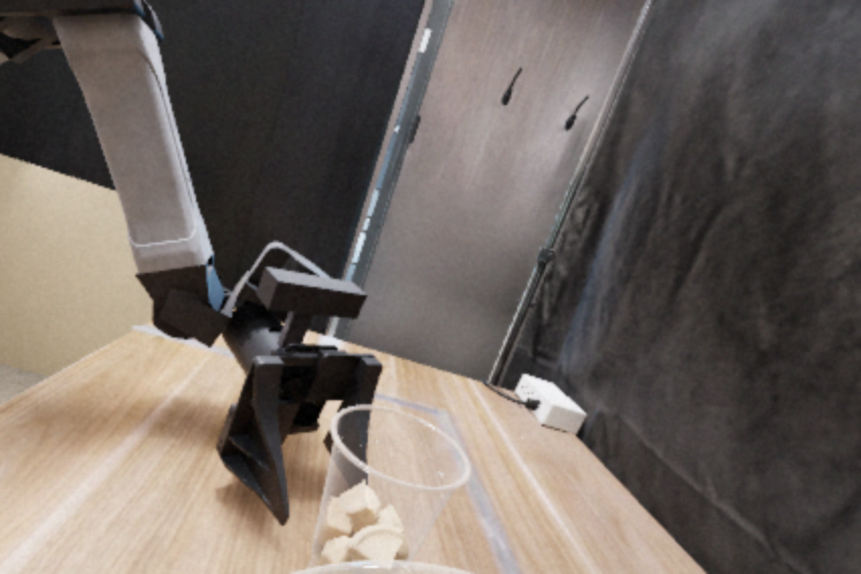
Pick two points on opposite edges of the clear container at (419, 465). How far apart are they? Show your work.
Physical size ≈ 7.7 cm
Edges: (325, 483), (448, 503)
Size in pixels = √((448 − 325)² + (503 − 483)²) = 125 px
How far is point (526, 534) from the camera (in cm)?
45.1
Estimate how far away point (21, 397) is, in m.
0.396
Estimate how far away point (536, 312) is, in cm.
99.3
